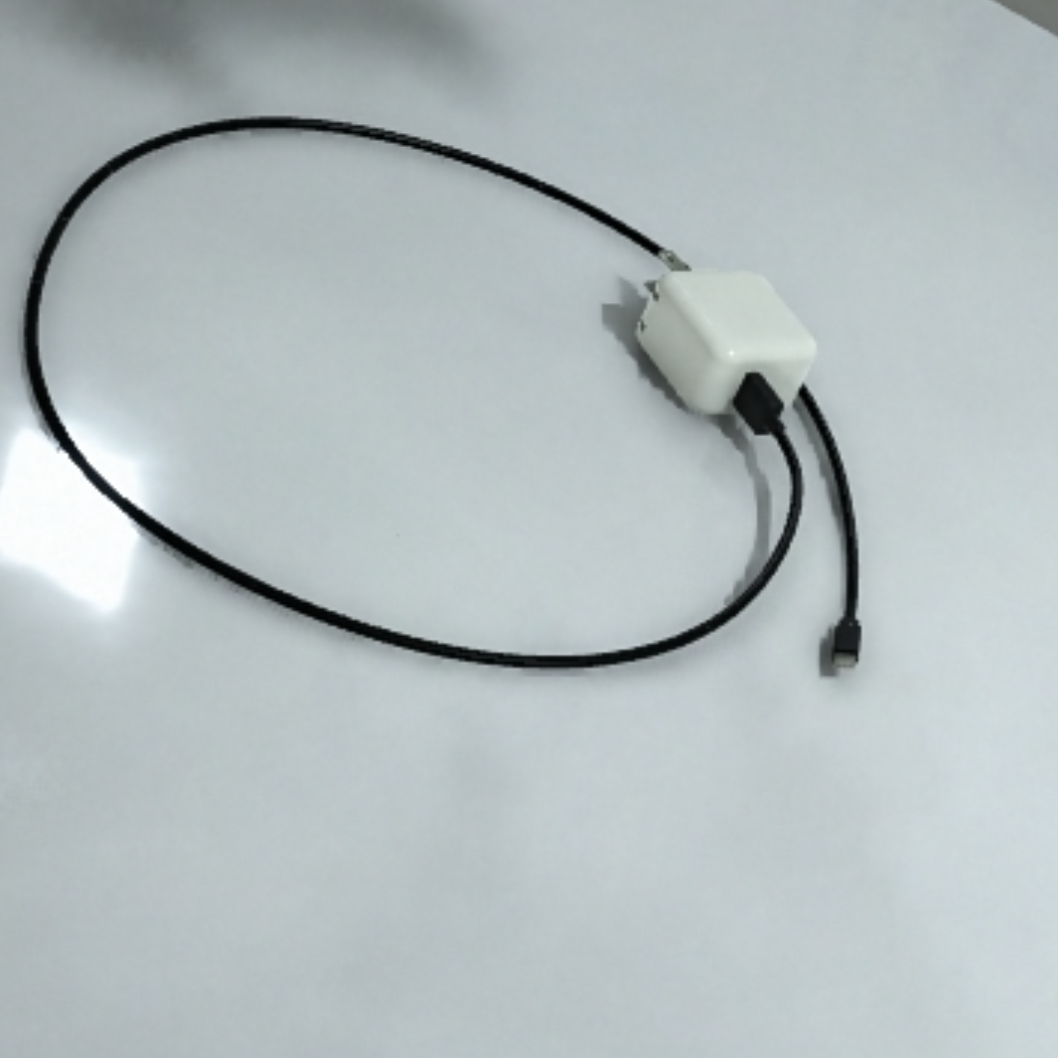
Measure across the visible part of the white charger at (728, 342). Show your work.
Actual span ≈ 5.8 cm
Edge pixels: (640, 320), (812, 363)
Span in pixels = √((812 - 640)² + (363 - 320)²) = 177 px
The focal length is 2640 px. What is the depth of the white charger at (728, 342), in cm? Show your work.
Distance from the camera = focal length · actual span / span in pixels = 2640 · 5.8 / 177 = 86.5 cm
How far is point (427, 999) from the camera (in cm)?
63.4
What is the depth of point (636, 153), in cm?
96.5
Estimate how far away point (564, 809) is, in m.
0.702
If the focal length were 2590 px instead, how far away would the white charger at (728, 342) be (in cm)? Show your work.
Distance from the camera = focal length · actual span / span in pixels = 2590 · 5.8 / 177 = 84.9 cm
